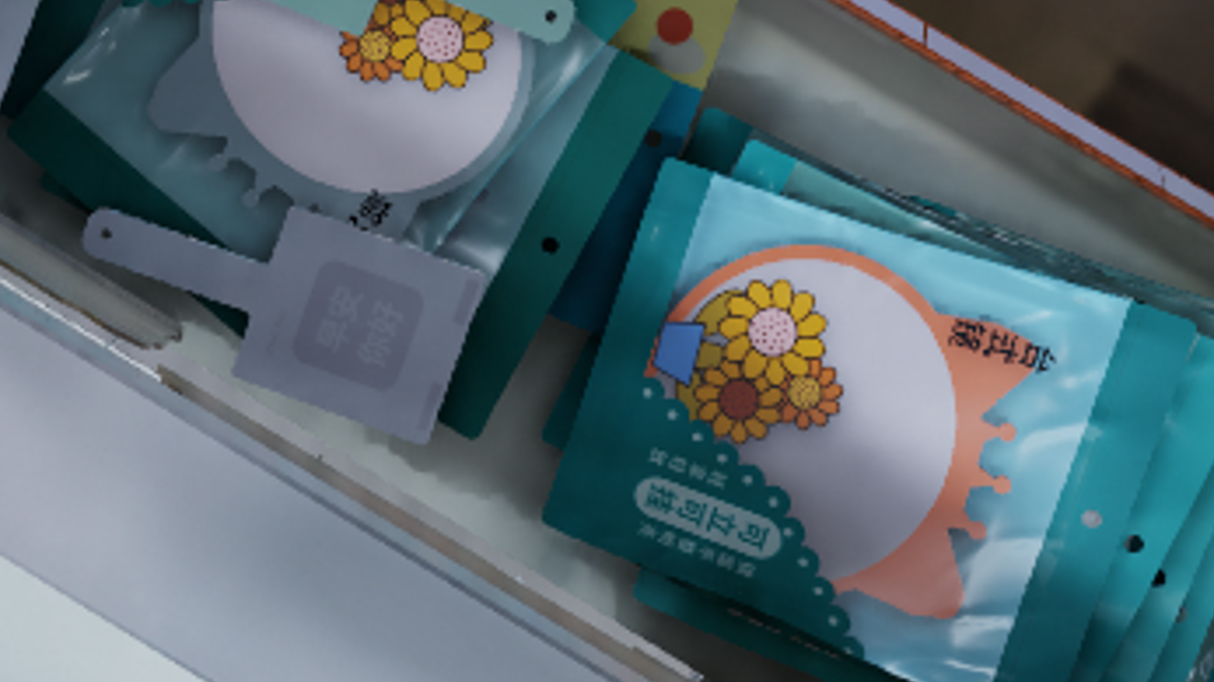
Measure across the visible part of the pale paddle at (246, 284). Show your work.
Actual span ≈ 17.3 cm
Endpoints: (88, 226), (454, 360)
Apparent span = √((454 - 88)² + (360 - 226)²) = 390 px
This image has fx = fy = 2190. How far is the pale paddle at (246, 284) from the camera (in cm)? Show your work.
Distance = focal length × actual span / apparent span = 2190 × 17.3 / 390 = 97.1 cm
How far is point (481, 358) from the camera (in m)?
0.99
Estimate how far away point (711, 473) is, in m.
0.96
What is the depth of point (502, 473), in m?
1.03
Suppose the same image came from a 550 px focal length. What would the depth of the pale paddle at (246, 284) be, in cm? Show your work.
Distance = focal length × actual span / apparent span = 550 × 17.3 / 390 = 24.4 cm
